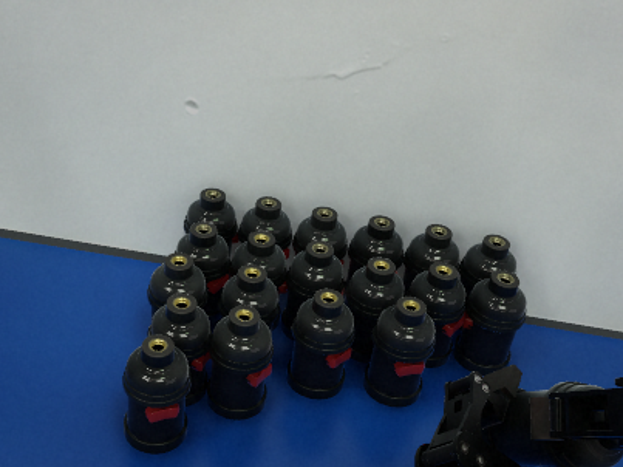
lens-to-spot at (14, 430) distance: 52.3 cm.
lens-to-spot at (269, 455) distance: 53.6 cm.
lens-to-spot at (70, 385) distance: 55.9 cm.
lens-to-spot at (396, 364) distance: 56.2 cm.
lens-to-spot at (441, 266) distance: 59.6 cm.
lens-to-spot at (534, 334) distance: 66.5 cm.
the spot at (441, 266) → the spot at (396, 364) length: 7.8 cm.
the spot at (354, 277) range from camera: 59.5 cm.
